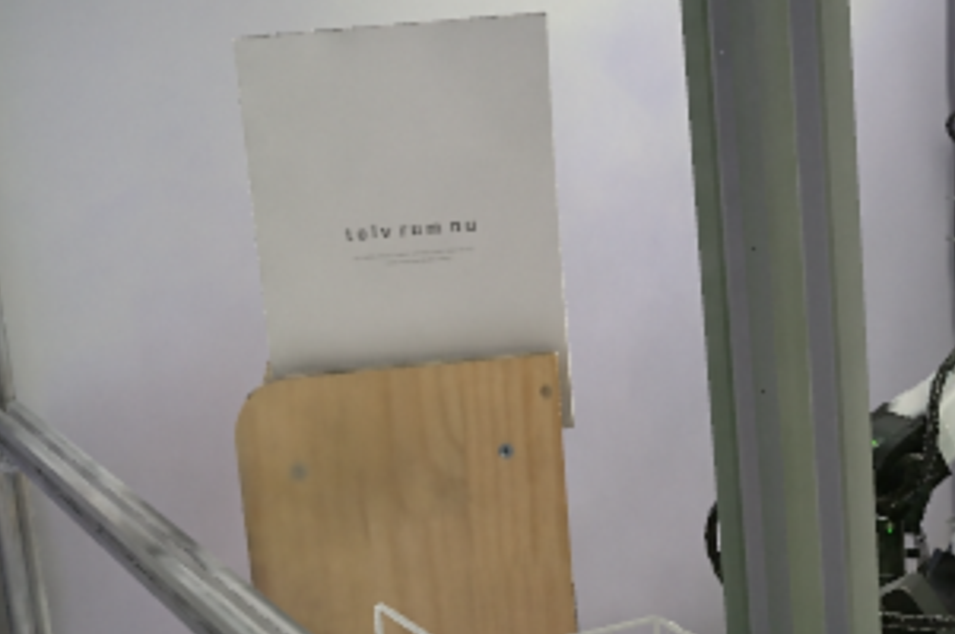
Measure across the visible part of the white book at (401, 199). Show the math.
Physical size ≈ 19.8 cm
Edges: (389, 25), (412, 360)
Size in pixels = √((412 - 389)² + (360 - 25)²) = 336 px
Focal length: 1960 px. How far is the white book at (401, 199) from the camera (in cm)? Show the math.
Depth = focal length · physical size / size in pixels = 1960 · 19.8 / 336 = 115.5 cm
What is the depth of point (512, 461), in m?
1.194
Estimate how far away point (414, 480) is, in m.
1.193
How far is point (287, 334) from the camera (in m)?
1.186
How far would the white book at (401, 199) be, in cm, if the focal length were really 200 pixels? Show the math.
Depth = focal length · physical size / size in pixels = 200 · 19.8 / 336 = 11.8 cm
